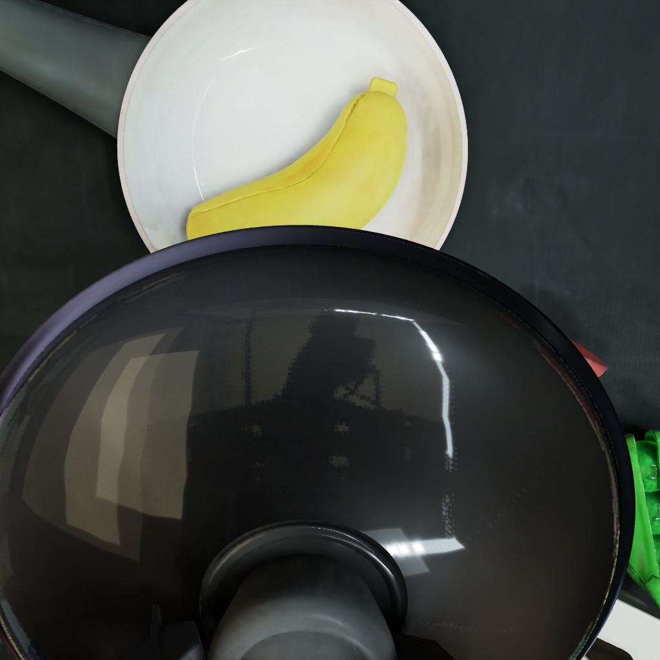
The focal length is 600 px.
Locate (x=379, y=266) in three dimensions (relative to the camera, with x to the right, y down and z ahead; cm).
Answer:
(0.7, -0.9, 8.7)

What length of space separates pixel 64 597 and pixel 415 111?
18.8 centimetres

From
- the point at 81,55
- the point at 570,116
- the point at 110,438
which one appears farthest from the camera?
the point at 570,116

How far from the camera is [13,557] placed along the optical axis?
0.317 ft

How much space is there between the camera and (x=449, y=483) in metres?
0.091

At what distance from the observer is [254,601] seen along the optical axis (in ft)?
0.266

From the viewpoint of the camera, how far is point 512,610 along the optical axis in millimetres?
99

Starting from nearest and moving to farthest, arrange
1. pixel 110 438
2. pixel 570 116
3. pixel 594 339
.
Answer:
pixel 110 438 < pixel 570 116 < pixel 594 339

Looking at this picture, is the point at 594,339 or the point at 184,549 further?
the point at 594,339

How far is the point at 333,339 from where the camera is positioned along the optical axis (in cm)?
8.5

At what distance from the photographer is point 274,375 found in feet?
0.281

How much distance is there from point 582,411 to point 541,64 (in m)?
0.172

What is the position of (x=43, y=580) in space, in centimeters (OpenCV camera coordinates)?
(-4.6, 4.1, 9.7)

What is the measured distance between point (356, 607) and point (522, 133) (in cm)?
19.8

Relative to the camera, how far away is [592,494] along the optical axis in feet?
0.316

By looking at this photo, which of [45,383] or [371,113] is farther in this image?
[371,113]

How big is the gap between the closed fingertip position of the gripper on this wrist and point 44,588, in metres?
0.042

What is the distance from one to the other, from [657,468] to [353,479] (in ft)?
0.673

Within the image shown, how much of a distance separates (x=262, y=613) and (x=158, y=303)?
45mm

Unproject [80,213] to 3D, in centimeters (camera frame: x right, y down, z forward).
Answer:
(-9.8, -4.6, 23.5)

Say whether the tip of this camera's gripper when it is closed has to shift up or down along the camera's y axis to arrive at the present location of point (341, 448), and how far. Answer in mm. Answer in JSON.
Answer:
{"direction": "up", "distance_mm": 29}

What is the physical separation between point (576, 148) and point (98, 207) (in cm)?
18.7

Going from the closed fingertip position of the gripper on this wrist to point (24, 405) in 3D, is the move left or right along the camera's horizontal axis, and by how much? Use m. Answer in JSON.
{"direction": "left", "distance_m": 0.042}

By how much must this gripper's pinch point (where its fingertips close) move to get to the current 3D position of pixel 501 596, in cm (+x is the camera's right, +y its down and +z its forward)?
(3.2, -0.3, 0.2)

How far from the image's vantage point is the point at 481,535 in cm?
9.4

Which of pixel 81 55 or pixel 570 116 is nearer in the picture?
pixel 81 55

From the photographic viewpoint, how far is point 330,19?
20.7 cm
